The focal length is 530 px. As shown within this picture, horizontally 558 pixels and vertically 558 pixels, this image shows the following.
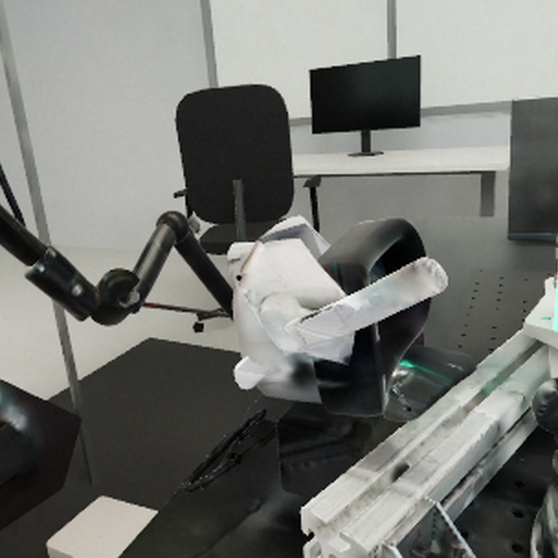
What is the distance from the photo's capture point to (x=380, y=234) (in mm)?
350

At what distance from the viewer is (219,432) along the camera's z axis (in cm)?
175.0

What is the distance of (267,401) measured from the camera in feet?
1.476

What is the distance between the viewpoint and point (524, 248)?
2.654 ft

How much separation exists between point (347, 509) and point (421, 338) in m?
0.194

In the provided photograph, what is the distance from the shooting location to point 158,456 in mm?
1644

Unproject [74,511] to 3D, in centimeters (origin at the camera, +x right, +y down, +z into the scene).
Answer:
(-56.8, 63.7, 142.9)

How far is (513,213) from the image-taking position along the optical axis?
0.831m

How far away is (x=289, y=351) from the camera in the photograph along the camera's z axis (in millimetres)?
301

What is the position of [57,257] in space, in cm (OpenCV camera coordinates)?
(-13.2, -1.3, 30.5)

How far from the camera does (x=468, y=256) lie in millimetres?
796

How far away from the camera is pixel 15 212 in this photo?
30.0 centimetres

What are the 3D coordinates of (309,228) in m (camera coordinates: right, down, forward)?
(0.019, -0.035, 0.370)
